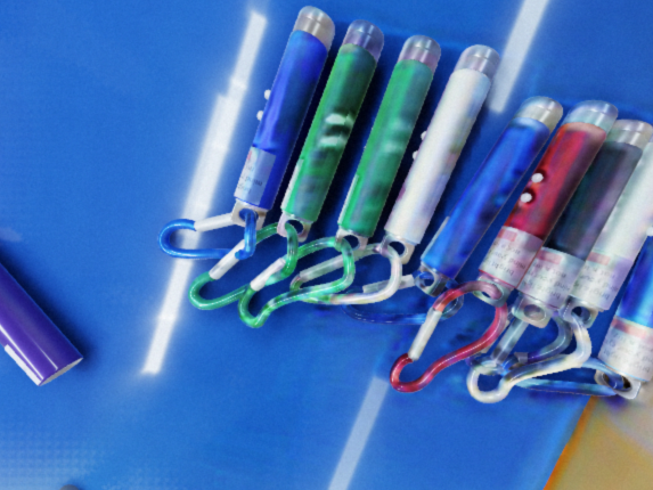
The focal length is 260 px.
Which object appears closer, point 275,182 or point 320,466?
point 275,182

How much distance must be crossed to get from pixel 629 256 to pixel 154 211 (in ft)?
0.526

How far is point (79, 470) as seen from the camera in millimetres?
119

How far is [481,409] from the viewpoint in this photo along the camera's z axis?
0.331ft

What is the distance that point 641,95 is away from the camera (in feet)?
0.265

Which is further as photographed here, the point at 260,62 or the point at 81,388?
the point at 81,388

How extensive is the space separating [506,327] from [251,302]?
0.315ft

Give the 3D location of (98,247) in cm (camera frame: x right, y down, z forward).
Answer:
(-8.5, 0.1, 10.4)

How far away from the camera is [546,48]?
0.267 ft

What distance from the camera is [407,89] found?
76 mm

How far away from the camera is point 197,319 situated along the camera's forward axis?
10.5 centimetres

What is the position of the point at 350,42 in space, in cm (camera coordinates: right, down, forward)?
(0.8, -6.1, 7.6)

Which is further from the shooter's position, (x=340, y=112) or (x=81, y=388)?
(x=81, y=388)

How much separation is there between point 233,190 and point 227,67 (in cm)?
4.2

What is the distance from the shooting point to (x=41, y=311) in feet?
0.348

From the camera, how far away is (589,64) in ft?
0.265

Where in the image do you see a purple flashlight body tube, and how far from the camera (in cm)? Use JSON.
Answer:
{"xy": [15, 304], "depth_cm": 10.0}

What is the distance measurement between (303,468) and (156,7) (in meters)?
0.179
